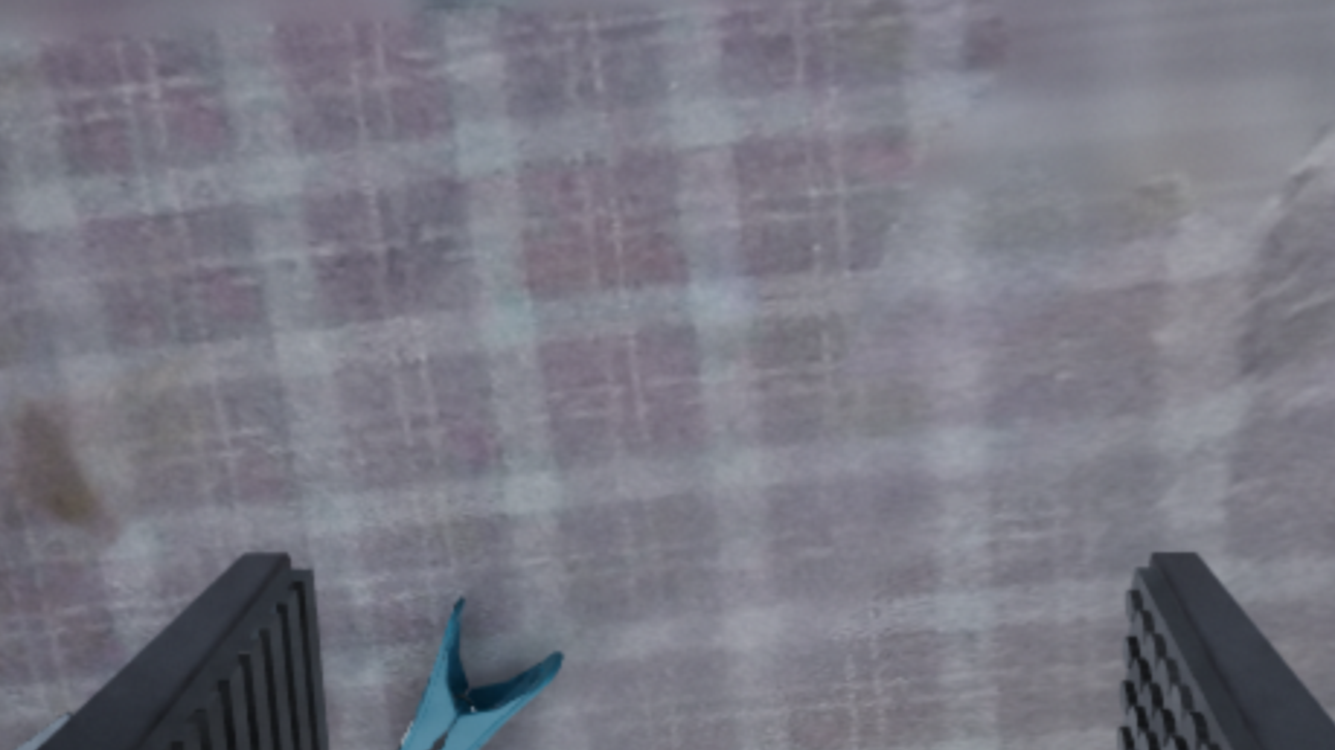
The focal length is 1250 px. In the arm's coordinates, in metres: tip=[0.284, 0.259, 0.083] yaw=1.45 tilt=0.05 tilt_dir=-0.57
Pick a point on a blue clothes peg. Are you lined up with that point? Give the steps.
Blue clothes peg: pixel (481, 710)
Spot straight below the gripper: (772, 256)
Error right in the picture ≈ -0.065 m
Error up in the picture ≈ -0.105 m
Picture right, in the arm's axes = (cos(yaw), sin(yaw)) = (cos(1.45), sin(1.45)) = (0.121, 0.993)
Picture up, in the arm's axes = (-sin(yaw), cos(yaw)) = (-0.993, 0.121)
Move = error right × picture right + error up × picture up = -0.065 × (0.121, 0.993) + (-0.105) × (-0.993, 0.121) = (0.096, -0.077) m
Target = tip + move = (0.284, 0.259) + (0.096, -0.077) = (0.380, 0.182) m
Length of the move = √(0.096² + (-0.077)²) = 0.123 m
Lined up (within 0.02 m)? 0.123 ≥ 0.02, so no
